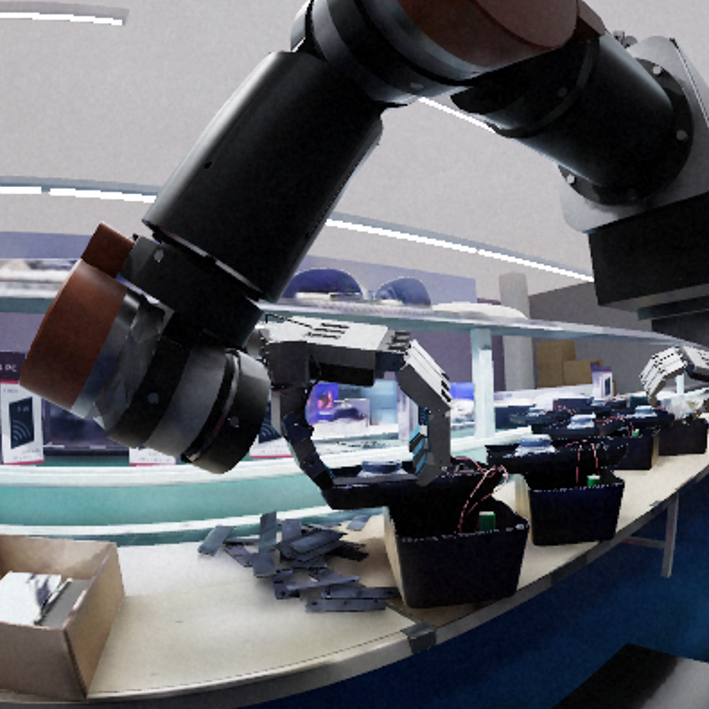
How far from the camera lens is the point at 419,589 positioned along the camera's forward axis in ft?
1.31

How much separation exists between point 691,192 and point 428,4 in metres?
0.30

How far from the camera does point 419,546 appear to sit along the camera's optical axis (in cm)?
39.9

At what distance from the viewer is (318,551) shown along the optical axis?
0.55 meters

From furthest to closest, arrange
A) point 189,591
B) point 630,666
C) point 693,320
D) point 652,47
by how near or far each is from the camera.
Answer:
point 630,666 → point 189,591 → point 693,320 → point 652,47

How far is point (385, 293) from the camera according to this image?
4.695 feet

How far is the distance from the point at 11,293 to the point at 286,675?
1009 mm

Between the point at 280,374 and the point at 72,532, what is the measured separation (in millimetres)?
468

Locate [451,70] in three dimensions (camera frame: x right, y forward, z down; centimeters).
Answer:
(5.6, 21.7, -16.7)

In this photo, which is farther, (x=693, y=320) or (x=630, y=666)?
(x=630, y=666)

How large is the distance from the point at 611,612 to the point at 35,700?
6.165 feet

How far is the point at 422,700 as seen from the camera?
103.6cm

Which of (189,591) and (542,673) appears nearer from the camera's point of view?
(189,591)

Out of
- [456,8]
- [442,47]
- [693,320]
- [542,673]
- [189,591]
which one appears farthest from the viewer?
[542,673]

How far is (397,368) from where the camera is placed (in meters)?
0.41

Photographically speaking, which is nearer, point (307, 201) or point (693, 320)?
point (307, 201)

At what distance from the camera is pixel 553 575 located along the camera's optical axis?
0.45 metres

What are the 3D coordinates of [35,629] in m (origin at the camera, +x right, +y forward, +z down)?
(-0.227, 0.210, 0.195)

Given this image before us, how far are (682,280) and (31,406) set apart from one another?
5.325 ft

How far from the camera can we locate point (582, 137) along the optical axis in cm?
27.4

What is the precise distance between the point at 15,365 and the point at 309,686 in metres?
1.48

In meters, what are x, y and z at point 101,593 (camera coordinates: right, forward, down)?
(-0.238, 0.322, 0.224)

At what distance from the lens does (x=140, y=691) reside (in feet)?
0.80
